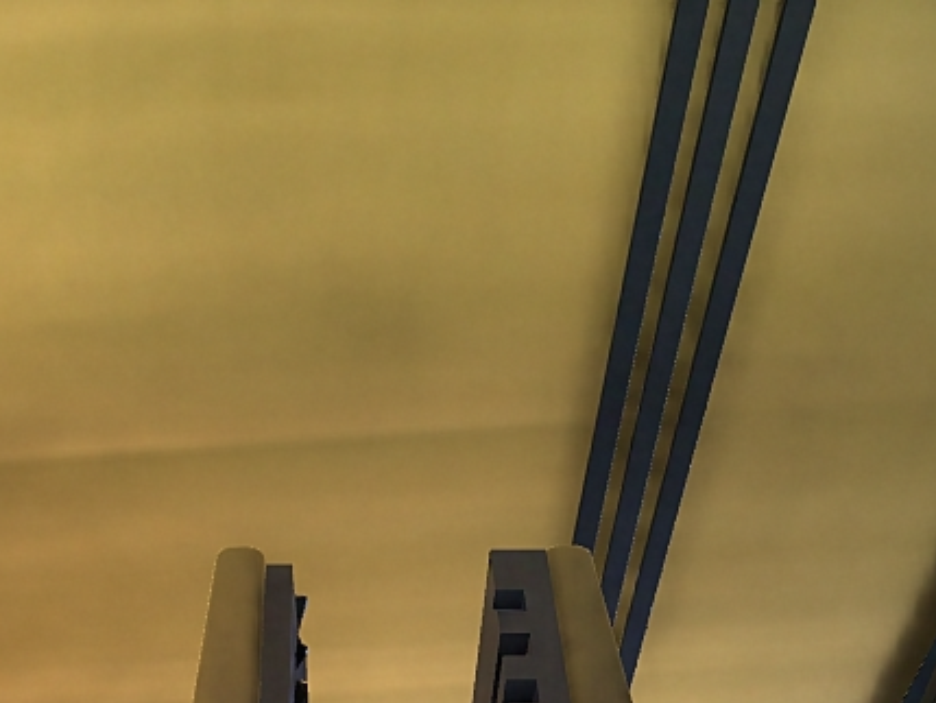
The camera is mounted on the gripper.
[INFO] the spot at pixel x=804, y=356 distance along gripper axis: 5.4 cm
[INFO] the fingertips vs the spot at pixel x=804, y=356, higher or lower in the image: Lower
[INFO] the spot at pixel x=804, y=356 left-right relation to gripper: Right
